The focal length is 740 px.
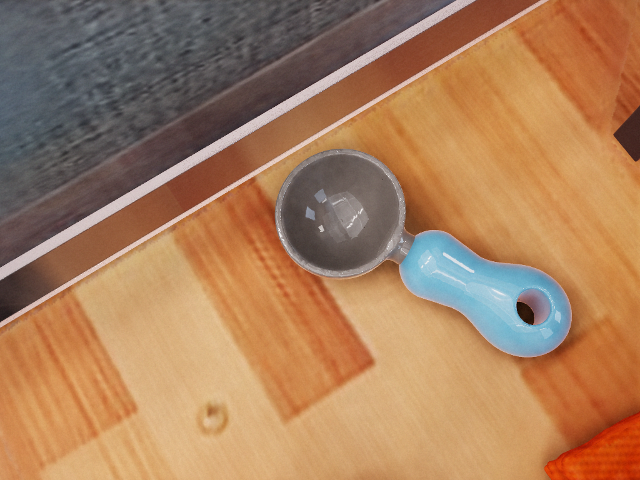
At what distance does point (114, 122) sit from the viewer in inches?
8.14

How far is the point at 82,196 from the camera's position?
0.761ft

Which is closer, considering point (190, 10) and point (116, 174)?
point (190, 10)

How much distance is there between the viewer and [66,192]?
8.85 inches

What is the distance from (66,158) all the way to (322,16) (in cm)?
8.6

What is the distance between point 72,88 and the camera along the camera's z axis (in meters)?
0.184

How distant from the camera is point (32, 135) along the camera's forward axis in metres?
0.191

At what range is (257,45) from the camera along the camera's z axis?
21.5 cm

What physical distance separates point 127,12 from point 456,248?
10.1 centimetres

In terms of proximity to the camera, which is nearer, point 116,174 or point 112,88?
point 112,88

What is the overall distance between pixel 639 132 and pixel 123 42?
0.473ft

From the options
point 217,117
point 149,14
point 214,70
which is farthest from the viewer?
point 217,117

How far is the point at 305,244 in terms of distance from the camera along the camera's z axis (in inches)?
8.32

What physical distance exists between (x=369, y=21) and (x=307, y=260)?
87 mm

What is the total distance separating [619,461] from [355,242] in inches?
3.55

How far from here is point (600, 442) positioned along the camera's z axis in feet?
0.627

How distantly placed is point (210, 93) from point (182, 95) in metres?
0.011

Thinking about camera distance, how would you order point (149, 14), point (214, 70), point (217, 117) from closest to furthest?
1. point (149, 14)
2. point (214, 70)
3. point (217, 117)

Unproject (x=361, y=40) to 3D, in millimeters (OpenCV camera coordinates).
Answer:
(14, -67, 249)

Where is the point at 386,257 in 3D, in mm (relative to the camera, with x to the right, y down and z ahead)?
(18, 5, 197)

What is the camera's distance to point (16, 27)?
156 millimetres

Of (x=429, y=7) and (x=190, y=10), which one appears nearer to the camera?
(x=190, y=10)

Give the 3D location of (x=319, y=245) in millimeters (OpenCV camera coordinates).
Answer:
(0, 2, 214)
